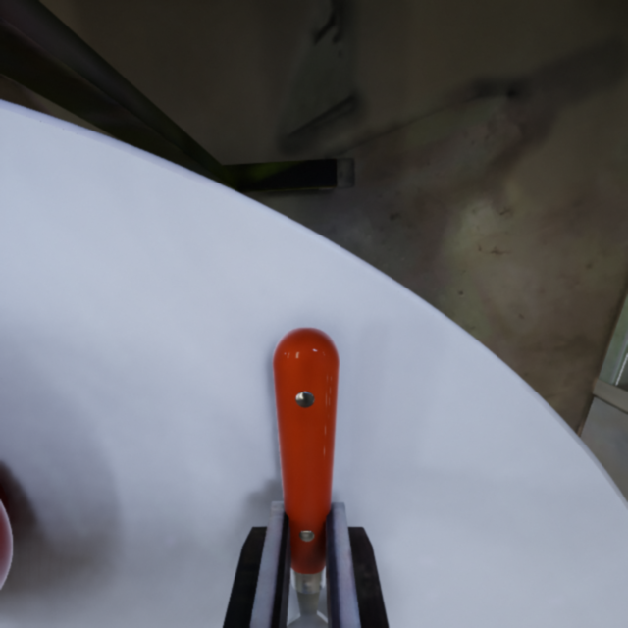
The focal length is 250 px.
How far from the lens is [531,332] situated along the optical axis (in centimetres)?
86.7

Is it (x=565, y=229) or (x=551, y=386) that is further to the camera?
(x=551, y=386)

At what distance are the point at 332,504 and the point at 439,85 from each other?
975 millimetres

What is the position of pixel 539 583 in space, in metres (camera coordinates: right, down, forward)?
(0.111, 0.132, 0.120)

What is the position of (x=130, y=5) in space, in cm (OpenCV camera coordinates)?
(-47.3, -79.3, 62.9)

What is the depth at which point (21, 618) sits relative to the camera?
5.02 inches

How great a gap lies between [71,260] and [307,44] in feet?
2.971

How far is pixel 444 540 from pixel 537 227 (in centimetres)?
99.9

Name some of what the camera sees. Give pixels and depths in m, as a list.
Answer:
- red handled fork (303, 491): 0.071 m

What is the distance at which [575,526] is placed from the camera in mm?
110

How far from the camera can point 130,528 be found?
0.111m

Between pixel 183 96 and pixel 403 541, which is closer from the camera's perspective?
pixel 403 541

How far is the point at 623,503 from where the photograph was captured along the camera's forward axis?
107mm

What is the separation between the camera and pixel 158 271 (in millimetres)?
81

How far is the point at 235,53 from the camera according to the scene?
2.153 ft

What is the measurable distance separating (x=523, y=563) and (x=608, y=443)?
126.9cm

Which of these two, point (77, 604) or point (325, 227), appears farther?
point (325, 227)

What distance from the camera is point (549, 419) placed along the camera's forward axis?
0.314 ft
